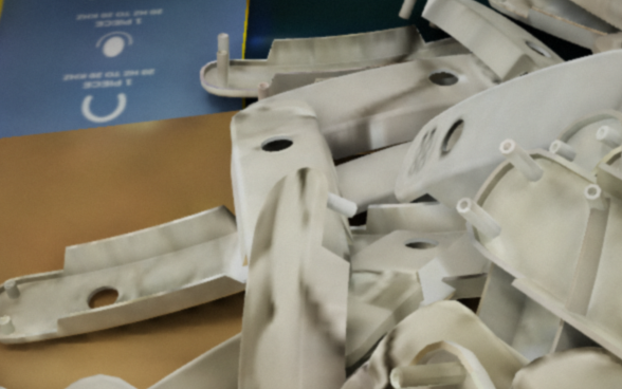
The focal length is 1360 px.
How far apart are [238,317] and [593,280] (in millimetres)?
137

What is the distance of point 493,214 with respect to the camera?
0.265 meters

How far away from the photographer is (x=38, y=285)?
14.69 inches

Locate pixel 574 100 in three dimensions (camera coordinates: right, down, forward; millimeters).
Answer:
(57, -20, 291)

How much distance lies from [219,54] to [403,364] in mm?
185

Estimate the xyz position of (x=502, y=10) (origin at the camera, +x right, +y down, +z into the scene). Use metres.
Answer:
(0.061, -0.058, 0.429)

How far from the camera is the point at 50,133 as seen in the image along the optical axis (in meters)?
0.420

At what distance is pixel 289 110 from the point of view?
14.80 inches

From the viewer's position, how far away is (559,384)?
0.735ft

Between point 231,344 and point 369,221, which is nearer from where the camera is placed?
point 231,344

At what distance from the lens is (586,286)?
0.244m

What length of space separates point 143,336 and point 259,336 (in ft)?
0.277

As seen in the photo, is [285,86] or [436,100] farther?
[285,86]

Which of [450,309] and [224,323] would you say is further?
[224,323]

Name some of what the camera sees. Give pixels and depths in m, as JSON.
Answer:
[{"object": "off-white plastic casing", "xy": [189, 257], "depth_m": 0.367}]

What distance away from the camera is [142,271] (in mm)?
369

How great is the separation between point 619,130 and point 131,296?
0.152 m

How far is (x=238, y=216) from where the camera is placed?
340mm
